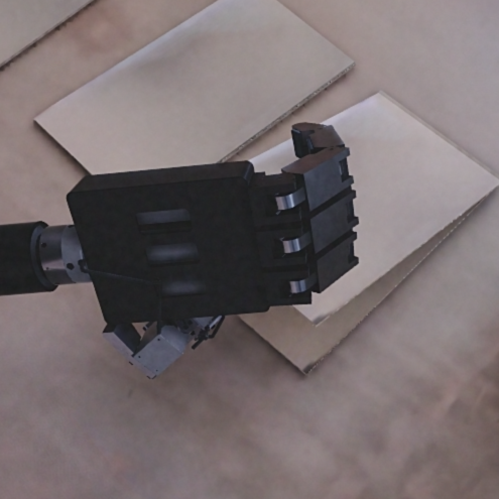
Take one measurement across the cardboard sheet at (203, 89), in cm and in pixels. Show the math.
True size ≈ 31.1 cm
Edges: (82, 167), (307, 24)
Size in pixels = √((307 - 82)² + (167 - 24)²) = 267 px
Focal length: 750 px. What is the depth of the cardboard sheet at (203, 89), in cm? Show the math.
Depth = focal length · true size / size in pixels = 750 · 31.1 / 267 = 87.4 cm
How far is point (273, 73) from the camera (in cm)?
84.1
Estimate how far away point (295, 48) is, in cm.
85.7
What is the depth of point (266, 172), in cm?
71.2
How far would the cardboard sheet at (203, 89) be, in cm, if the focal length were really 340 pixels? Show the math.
Depth = focal length · true size / size in pixels = 340 · 31.1 / 267 = 39.6 cm
